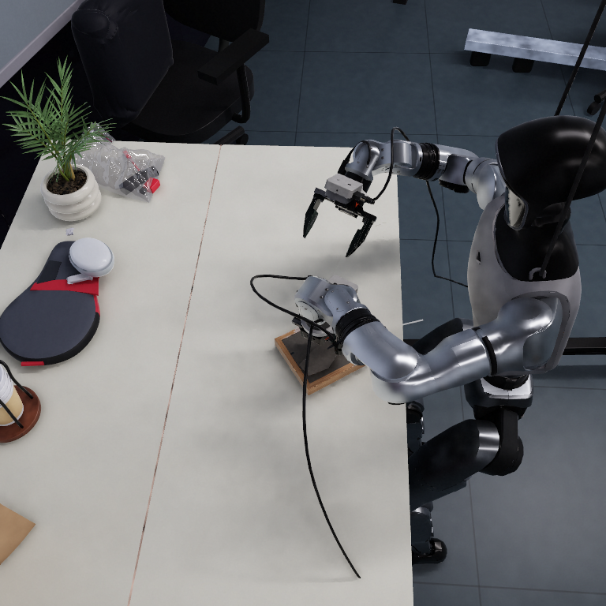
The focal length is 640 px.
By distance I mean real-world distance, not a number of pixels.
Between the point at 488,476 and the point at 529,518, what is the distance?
150mm

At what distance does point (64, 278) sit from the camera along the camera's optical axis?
124.9cm

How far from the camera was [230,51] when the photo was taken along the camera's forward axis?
191.7 cm

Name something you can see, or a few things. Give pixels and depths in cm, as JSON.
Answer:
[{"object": "green plant", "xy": [68, 201], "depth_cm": 132.2}]

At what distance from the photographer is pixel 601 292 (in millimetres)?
2219

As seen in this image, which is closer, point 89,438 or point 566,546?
point 89,438

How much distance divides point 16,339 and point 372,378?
2.267 feet

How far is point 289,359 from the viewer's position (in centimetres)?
113.1

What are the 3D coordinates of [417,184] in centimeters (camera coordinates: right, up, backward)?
(45.3, 47.2, -255.6)

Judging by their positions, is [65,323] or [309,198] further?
[309,198]

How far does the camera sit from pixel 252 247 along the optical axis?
1.320 meters

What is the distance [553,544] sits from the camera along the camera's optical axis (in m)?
1.727

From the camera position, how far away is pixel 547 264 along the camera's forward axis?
2.858 ft

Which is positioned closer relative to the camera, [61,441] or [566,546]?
[61,441]

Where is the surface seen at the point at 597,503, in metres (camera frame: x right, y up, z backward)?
(0.821, -0.557, -1.790)

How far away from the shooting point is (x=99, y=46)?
6.021 feet

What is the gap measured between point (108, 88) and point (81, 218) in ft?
2.480

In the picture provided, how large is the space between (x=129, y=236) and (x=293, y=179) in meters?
0.379
